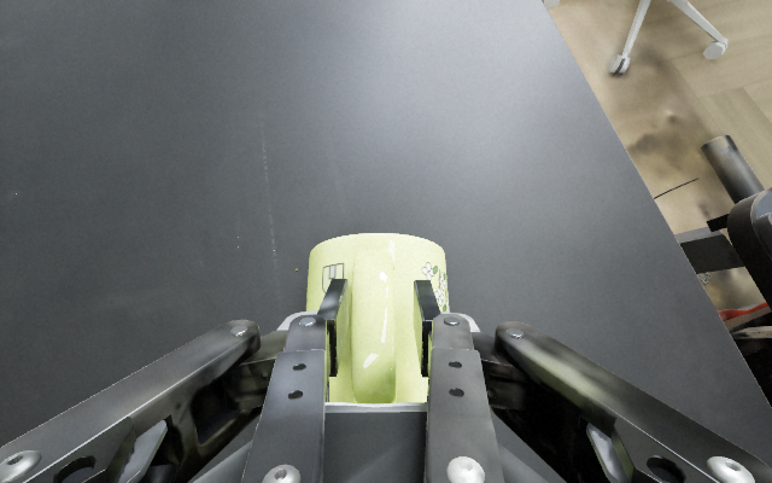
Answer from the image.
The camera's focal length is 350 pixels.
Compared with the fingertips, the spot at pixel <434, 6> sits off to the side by 5.1cm right.
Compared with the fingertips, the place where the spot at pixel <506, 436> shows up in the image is lower.
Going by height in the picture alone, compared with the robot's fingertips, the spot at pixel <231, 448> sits lower.
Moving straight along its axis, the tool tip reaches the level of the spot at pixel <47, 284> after 10.0cm.
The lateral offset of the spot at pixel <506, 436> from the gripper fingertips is 8.0cm right.
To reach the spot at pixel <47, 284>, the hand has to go left.
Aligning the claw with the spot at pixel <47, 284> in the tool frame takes 24.5cm left and 3.4cm down.
